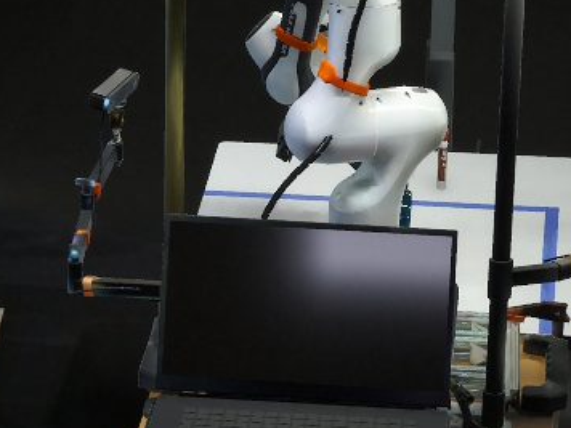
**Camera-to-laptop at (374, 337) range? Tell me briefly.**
12.5 ft or so.

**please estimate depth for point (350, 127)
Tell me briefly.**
Around 13.6 ft.

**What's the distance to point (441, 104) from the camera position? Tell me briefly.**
Roughly 13.8 ft.

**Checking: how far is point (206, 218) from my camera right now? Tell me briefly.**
Looks like 12.6 ft.

